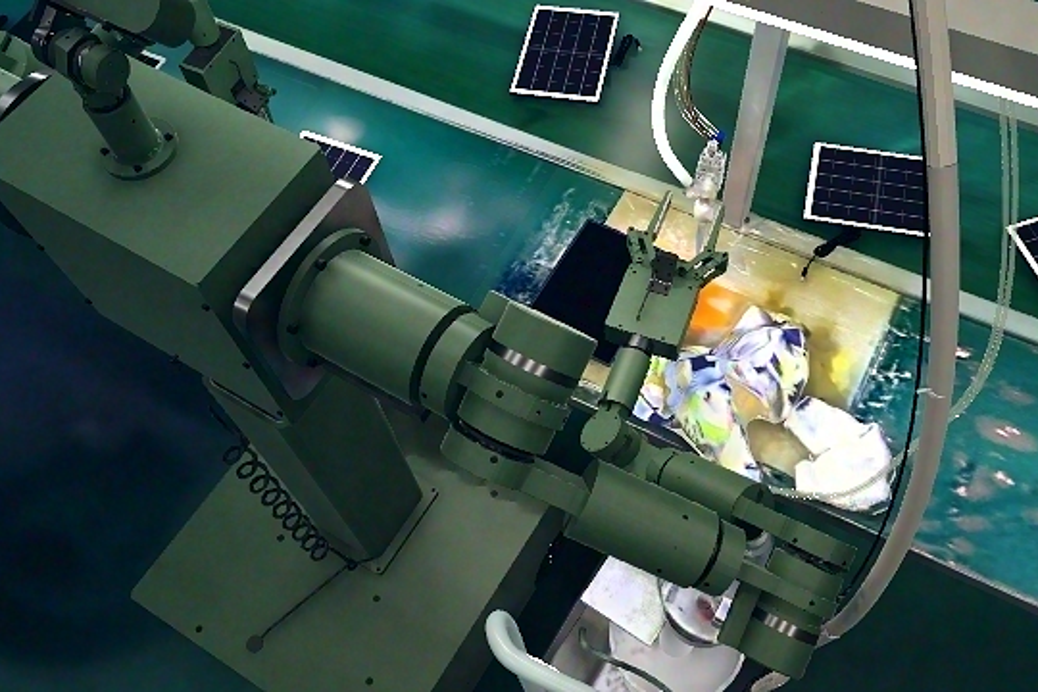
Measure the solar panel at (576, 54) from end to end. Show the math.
Physical span ≈ 15.0 cm
Endpoints: (524, 43), (607, 62)
Apparent span = √((607 − 524)² + (62 − 43)²) = 85 px
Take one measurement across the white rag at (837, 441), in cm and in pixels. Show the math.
Physical span ≈ 11.9 cm
Endpoints: (831, 405), (847, 490)
Apparent span = √((847 − 831)² + (490 − 405)²) = 86 px
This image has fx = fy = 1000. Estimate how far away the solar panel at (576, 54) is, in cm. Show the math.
Depth = focal length × physical span ÷ apparent span = 1000 × 15.0 ÷ 85 = 176.5 cm
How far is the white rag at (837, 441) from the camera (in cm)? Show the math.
Depth = focal length × physical span ÷ apparent span = 1000 × 11.9 ÷ 86 = 138.4 cm
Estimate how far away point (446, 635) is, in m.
1.642
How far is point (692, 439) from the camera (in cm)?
130.5
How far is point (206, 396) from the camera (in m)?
2.256
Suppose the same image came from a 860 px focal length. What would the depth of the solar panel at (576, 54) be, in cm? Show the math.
Depth = focal length × physical span ÷ apparent span = 860 × 15.0 ÷ 85 = 151.8 cm
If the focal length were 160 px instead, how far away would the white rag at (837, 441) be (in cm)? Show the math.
Depth = focal length × physical span ÷ apparent span = 160 × 11.9 ÷ 86 = 22.1 cm
